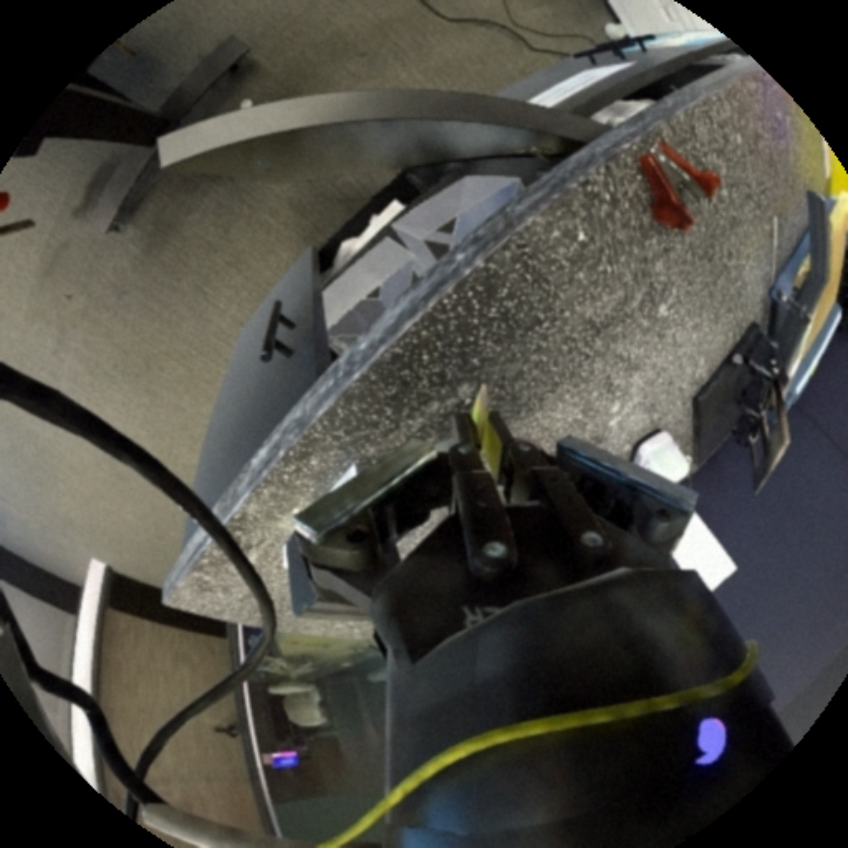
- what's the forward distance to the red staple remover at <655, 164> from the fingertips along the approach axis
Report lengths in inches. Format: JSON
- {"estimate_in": 0.6}
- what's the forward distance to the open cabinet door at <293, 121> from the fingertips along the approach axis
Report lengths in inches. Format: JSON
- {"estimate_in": 0.5}
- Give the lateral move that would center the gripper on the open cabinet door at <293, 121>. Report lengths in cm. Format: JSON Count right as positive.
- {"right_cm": -9.2}
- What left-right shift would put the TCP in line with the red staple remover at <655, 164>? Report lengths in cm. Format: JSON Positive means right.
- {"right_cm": 10.8}
